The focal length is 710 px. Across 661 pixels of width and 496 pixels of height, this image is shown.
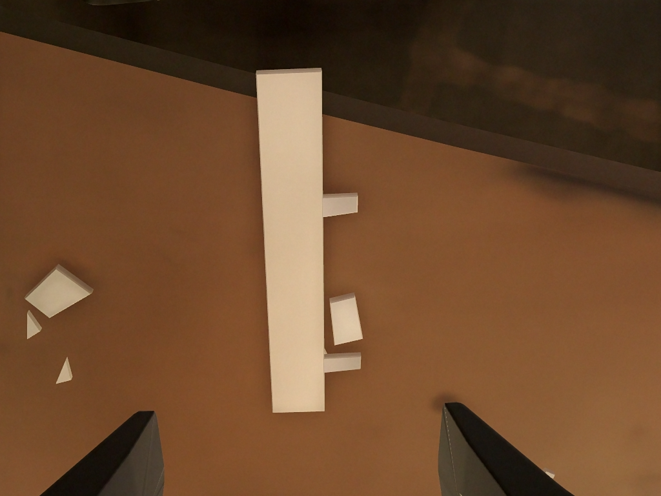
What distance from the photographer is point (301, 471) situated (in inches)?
7.58

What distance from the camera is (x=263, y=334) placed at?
0.172 m

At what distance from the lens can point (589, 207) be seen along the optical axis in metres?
0.160

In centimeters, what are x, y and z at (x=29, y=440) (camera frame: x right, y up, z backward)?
(-7.7, -4.9, -18.3)

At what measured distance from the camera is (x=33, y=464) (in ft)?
0.613

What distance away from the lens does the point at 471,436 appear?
0.098 metres

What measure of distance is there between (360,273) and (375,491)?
69 mm

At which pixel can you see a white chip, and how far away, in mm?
(64, 283), 159 mm

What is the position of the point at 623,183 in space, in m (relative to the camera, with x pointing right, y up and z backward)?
(0.066, 0.014, -0.160)

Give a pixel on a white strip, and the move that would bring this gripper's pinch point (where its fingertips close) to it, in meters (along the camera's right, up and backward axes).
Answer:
(287,203), offset (-0.004, 0.040, -0.036)

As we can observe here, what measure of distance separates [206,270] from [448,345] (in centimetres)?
6.2

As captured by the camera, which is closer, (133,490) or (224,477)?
(133,490)

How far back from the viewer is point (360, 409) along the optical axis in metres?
0.184

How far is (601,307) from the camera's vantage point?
173mm

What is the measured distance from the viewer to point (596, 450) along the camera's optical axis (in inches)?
7.66

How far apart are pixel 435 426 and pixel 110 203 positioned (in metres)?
0.100

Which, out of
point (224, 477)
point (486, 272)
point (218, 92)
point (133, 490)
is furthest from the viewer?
point (224, 477)

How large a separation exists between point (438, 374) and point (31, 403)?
0.102 metres

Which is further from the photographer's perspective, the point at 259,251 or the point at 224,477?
the point at 224,477
